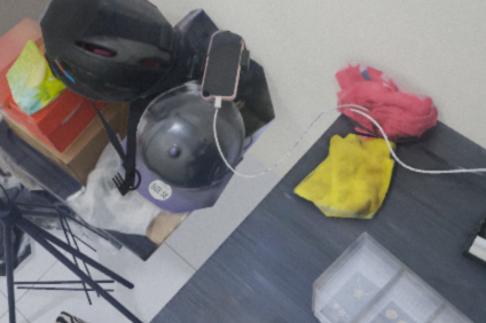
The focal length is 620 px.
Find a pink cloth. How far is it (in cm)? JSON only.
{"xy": [370, 99], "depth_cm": 97.2}
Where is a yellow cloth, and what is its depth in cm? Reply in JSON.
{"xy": [360, 184], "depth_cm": 92.4}
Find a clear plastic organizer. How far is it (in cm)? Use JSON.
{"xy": [408, 312], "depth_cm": 70.9}
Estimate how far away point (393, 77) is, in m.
0.968
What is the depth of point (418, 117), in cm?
94.7
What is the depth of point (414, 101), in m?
0.945
